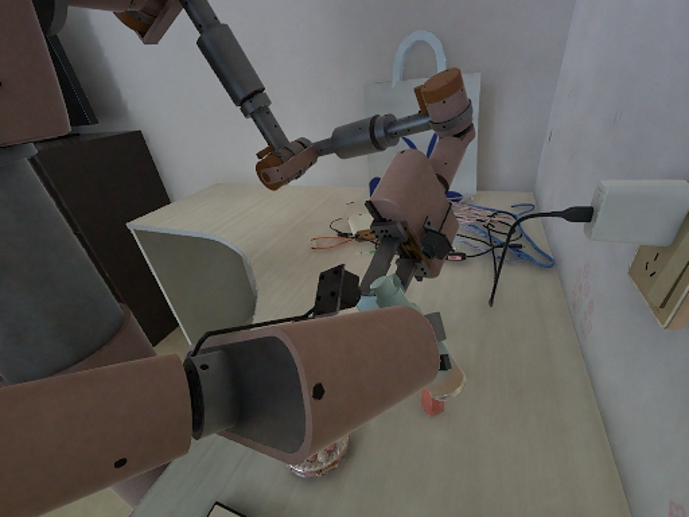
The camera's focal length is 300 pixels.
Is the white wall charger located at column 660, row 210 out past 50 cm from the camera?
No.

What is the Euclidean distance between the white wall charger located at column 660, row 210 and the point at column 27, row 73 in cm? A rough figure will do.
62 cm.

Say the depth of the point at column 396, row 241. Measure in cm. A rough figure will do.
33 cm.

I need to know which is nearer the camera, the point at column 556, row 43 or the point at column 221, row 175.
The point at column 556, row 43.

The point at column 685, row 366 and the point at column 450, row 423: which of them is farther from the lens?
The point at column 450, row 423.

